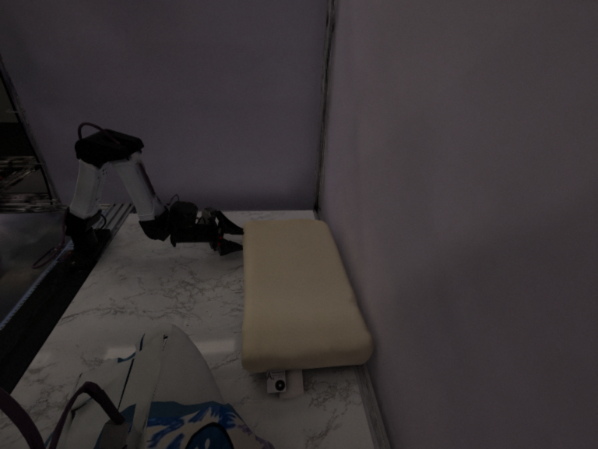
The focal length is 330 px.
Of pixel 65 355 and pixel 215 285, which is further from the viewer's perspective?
pixel 215 285

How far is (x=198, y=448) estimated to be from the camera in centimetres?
36.7

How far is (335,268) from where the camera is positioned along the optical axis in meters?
0.888

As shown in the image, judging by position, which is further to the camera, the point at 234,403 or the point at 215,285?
the point at 215,285

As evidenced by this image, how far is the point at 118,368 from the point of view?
0.583m

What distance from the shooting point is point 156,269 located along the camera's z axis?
38.86 inches

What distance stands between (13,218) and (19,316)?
21.90 inches

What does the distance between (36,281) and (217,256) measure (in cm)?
49.5

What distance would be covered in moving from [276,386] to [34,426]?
1.761 ft

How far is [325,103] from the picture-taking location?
1.154 meters

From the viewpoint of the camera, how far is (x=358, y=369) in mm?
743

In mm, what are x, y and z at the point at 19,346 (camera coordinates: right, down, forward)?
(-634, 277, 747)

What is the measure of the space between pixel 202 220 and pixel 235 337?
40.7cm

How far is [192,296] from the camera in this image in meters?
0.898

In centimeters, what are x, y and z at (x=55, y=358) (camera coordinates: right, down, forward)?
(-53.7, 29.6, 72.6)

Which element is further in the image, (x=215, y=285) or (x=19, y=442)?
(x=215, y=285)

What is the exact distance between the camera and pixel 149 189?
0.882 m
